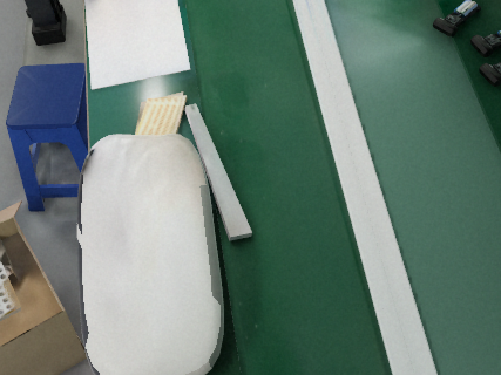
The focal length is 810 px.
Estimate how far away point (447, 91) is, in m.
2.372
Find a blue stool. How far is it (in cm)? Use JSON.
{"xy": [56, 103], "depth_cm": 288.1}
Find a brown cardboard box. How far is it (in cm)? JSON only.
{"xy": [39, 362], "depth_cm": 264.7}
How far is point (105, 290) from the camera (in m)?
2.004
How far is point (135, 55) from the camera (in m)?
2.622
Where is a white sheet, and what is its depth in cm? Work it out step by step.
Pixel: (148, 12)
Edges: (88, 42), (181, 23)
Apparent size = √((181 - 88)² + (42 - 23)²) = 95 px
True size ≈ 31.7 cm
Depth = focal length · true size / apparent size = 810 · 31.7 / 95 = 270.3 cm
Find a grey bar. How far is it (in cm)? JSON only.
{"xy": [230, 205], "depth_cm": 221.4}
